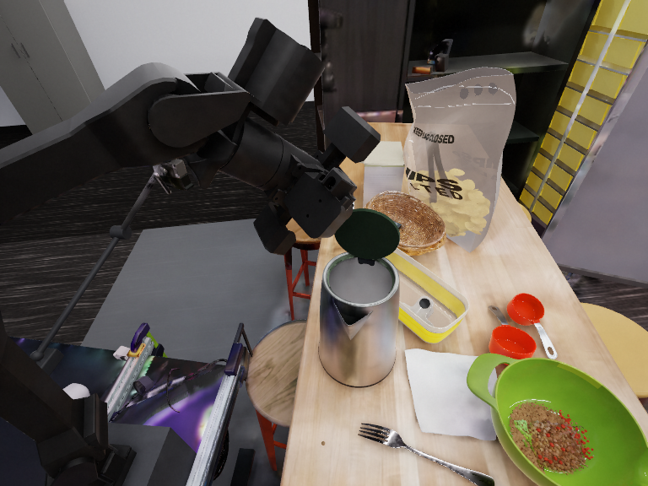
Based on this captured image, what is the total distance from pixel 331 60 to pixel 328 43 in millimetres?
71

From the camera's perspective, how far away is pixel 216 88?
25.6 cm

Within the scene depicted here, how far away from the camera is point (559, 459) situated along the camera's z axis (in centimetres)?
46.9

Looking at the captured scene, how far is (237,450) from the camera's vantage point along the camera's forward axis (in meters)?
1.35

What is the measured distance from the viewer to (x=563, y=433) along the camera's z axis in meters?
0.49

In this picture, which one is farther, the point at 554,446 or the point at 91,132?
the point at 554,446

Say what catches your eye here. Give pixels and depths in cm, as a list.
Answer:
- silver metal pitcher (359, 337): 48.2 cm
- green bowl (614, 466): 44.2 cm
- smaller red measuring cup (522, 308): 67.6 cm
- brown basket (416, 214): 87.0 cm
- metal fork (477, 477): 46.4 cm

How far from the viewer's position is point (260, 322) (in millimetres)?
1838

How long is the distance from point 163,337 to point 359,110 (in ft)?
5.51

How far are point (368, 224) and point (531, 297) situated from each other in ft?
1.46

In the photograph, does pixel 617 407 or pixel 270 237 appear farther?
pixel 617 407

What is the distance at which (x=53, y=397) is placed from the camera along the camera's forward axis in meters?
0.35

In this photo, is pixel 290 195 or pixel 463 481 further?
pixel 463 481

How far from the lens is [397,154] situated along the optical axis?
92.5 centimetres

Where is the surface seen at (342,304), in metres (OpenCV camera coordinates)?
(0.027, 0.088, 0.452)

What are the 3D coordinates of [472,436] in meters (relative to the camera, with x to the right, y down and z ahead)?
(0.238, 0.311, 0.505)

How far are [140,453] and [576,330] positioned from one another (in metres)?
0.84

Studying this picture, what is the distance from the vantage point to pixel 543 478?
0.40 meters
